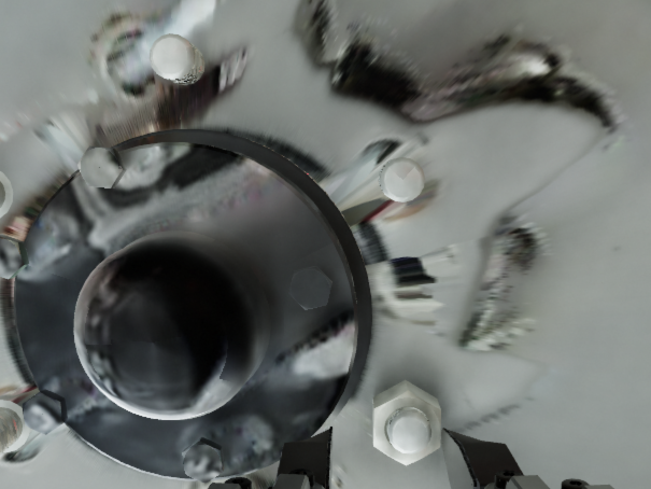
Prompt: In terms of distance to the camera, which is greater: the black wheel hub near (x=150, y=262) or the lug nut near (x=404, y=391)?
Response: The lug nut

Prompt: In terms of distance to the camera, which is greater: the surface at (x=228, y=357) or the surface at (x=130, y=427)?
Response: The surface at (x=130, y=427)

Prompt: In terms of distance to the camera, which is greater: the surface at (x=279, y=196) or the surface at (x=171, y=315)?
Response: The surface at (x=279, y=196)

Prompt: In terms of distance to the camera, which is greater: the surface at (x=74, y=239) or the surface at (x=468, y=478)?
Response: The surface at (x=74, y=239)

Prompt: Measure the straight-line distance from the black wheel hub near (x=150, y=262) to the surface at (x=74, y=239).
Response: About 4.3 centimetres

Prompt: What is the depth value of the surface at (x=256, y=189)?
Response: About 21.9 centimetres

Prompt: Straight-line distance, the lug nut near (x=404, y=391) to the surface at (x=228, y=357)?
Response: About 6.5 centimetres

